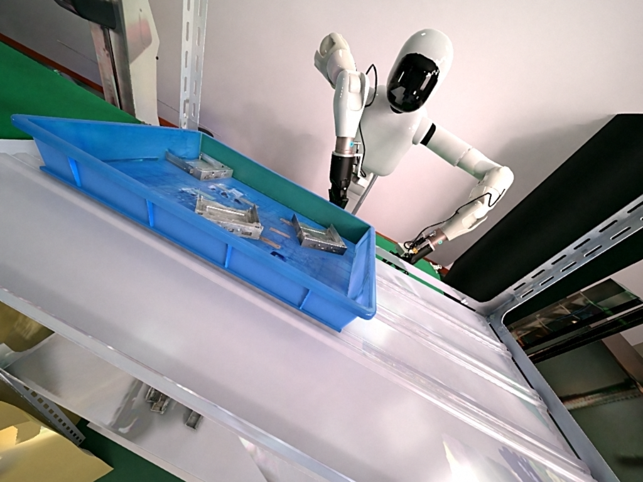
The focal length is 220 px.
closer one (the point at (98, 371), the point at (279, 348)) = the point at (279, 348)
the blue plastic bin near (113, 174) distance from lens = 28.6 cm
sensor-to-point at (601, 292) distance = 122.2 cm
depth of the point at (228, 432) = 53.3 cm
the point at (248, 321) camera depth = 28.5 cm
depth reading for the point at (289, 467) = 52.9 cm
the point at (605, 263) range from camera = 123.7 cm
